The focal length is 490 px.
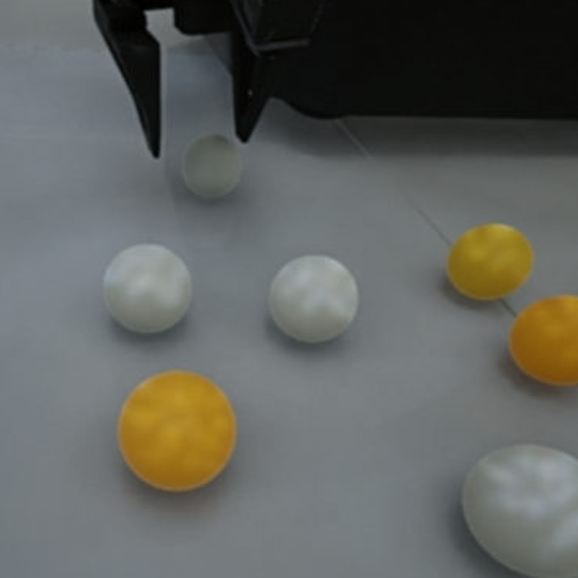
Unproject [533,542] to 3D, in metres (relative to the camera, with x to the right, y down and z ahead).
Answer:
(0.067, 0.075, 0.148)

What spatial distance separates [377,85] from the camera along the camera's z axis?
1.340ft

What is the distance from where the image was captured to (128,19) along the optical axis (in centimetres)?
24.9

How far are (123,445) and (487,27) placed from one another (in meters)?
0.402

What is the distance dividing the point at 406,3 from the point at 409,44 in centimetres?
2.7

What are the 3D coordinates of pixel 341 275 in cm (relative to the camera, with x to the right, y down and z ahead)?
(1.8, -0.3, 22.4)

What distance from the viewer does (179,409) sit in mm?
143

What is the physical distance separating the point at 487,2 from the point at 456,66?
4.1 centimetres

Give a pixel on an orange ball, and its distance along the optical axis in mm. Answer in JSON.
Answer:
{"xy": [552, 357], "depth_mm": 231}

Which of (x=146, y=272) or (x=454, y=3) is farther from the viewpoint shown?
(x=454, y=3)

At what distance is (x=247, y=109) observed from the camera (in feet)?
1.046

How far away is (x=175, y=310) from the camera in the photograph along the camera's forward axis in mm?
208

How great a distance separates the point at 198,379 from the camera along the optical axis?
0.156 metres

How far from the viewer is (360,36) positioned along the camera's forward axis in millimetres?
382

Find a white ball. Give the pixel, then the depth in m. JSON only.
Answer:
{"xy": [550, 520], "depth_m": 0.148}

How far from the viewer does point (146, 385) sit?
15.1cm

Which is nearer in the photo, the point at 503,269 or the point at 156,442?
the point at 156,442

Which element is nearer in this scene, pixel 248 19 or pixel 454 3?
pixel 248 19

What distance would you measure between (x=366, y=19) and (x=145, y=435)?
340mm
